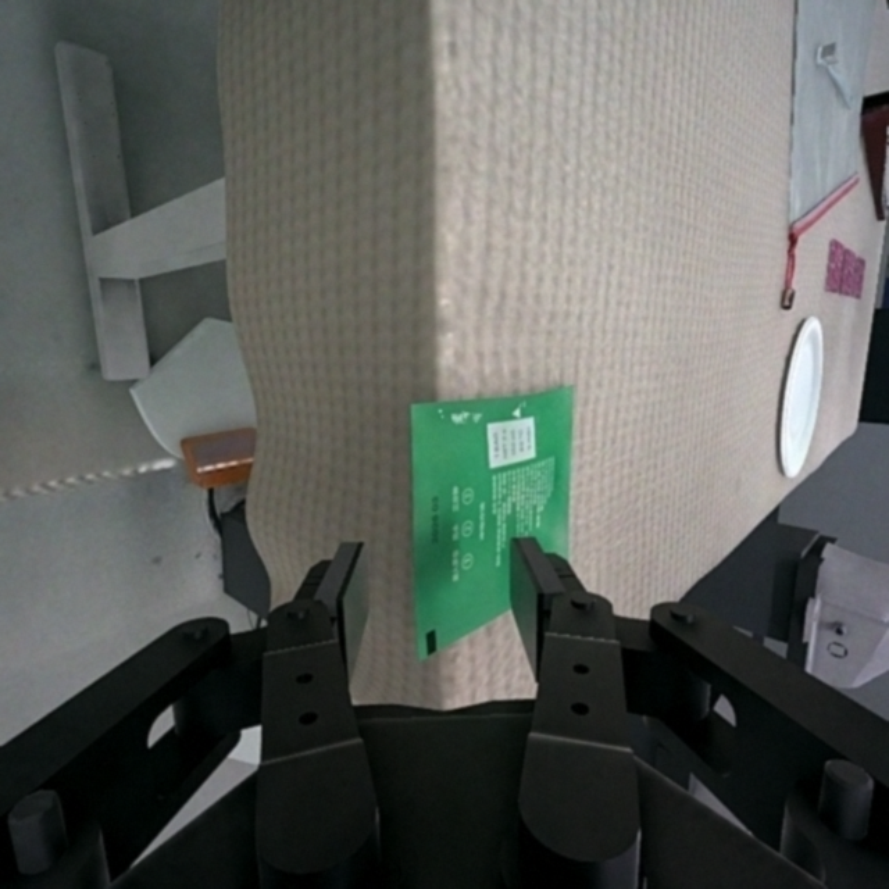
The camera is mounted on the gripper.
How far to go forward till I'm level with the green packet at column 520, row 453?
A: 5.5 cm B: 10.0 cm C: 1.7 cm D: 3.1 cm
Answer:
A
How far to go forward till I'm level with point column 371, row 396?
A: 4.2 cm B: 6.8 cm
Answer:
B
How far to go forward till I'm level with point column 289, row 268?
A: 10.3 cm B: 5.5 cm C: 19.6 cm
Answer:
A
